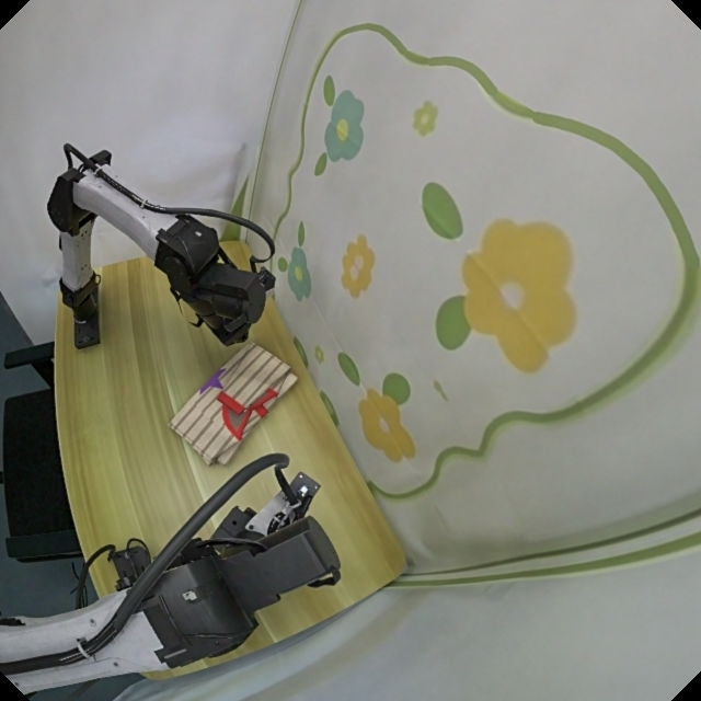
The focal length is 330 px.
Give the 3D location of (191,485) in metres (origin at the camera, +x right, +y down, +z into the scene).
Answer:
(-0.307, 0.261, 0.543)

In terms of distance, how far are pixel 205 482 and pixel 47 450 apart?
0.626m

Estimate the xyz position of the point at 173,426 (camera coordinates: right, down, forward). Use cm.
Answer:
(-35.7, 15.4, 58.2)

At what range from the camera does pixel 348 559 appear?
0.556 m

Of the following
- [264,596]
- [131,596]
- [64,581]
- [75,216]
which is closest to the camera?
[131,596]

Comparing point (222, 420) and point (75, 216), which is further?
point (222, 420)

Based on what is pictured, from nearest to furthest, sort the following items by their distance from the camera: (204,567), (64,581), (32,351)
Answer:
(204,567) < (32,351) < (64,581)

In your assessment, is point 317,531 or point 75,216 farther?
point 75,216

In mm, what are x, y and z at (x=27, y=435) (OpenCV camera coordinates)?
(-993, 261, 632)

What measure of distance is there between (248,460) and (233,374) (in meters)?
0.193

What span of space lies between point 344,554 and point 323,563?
0.419 metres

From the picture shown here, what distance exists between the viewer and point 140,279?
0.759m

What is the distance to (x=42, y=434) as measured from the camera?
2.159 ft

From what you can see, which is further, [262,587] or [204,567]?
[262,587]

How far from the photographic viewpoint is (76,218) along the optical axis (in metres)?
0.355

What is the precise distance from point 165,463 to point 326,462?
1.096 ft

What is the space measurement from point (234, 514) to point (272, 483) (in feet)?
0.933

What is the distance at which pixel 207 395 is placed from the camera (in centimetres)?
64.3

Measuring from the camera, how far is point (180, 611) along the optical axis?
14.5cm

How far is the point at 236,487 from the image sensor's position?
0.662 ft

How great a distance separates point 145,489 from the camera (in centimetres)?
50.5

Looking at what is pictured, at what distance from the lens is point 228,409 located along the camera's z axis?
2.084ft

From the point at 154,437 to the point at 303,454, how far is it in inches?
12.41
